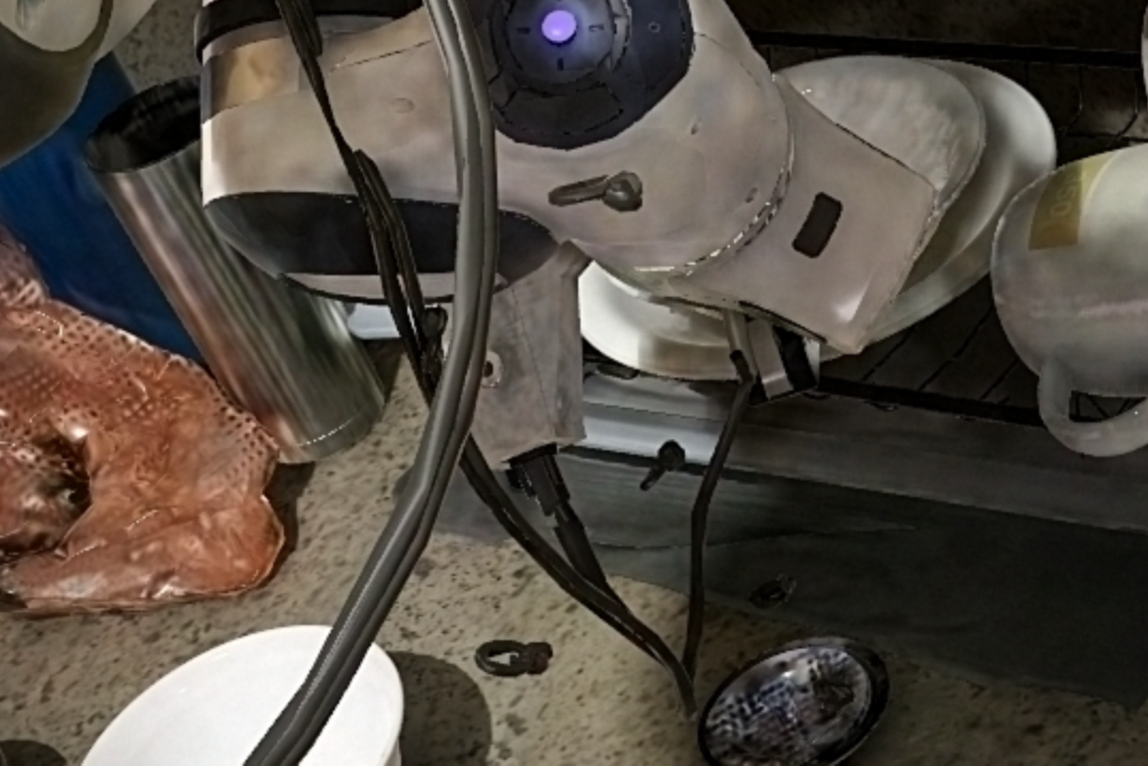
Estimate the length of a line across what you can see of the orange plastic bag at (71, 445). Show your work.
True size ≈ 20.1 cm
Endpoints: (3, 224), (122, 609)
Size in the image = √((122 − 3)² + (609 − 224)²) = 403 px
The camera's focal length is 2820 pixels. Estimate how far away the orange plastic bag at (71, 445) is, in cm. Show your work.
Distance from the camera = focal length × true size ÷ size in the image = 2820 × 20.1 ÷ 403 = 140.7 cm
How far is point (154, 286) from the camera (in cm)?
138.6
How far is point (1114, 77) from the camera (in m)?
1.337
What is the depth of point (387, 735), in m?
1.148
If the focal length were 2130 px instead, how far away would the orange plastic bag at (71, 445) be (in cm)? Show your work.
Distance from the camera = focal length × true size ÷ size in the image = 2130 × 20.1 ÷ 403 = 106.2 cm
